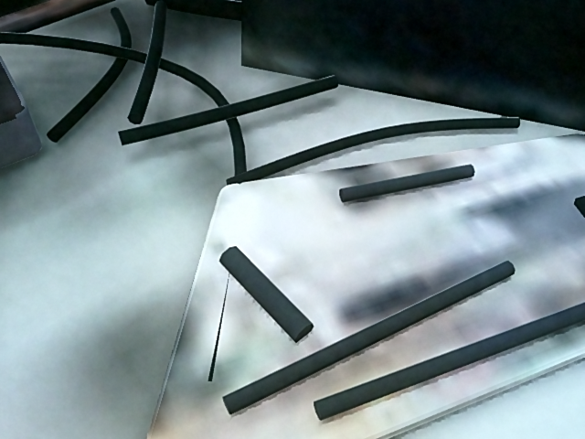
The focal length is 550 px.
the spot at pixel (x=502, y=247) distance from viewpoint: 0.142 m
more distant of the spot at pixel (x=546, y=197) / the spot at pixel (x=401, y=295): the spot at pixel (x=546, y=197)
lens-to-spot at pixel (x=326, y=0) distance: 0.167 m
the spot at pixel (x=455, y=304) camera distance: 0.131 m
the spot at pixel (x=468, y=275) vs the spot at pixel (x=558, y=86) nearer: the spot at pixel (x=468, y=275)
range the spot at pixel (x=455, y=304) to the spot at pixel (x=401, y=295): 0.013 m
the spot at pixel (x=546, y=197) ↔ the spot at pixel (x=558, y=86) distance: 0.040 m
